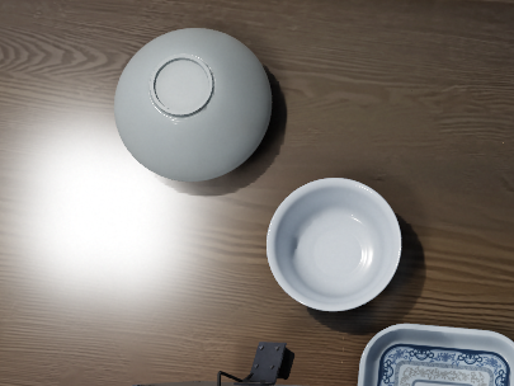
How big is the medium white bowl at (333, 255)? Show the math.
True span ≈ 11.9 cm
Edge pixels: (266, 244), (401, 244)
Apparent span = 401 − 266 = 135 px
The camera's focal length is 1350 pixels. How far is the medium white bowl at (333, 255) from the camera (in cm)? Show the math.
Distance from the camera = focal length × true span ÷ apparent span = 1350 × 11.9 ÷ 135 = 119.0 cm
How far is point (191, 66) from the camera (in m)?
1.182
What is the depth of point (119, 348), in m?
1.234
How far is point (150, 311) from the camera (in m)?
1.238
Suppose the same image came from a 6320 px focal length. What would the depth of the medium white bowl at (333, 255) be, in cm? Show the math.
Distance from the camera = focal length × true span ÷ apparent span = 6320 × 11.9 ÷ 135 = 557.1 cm
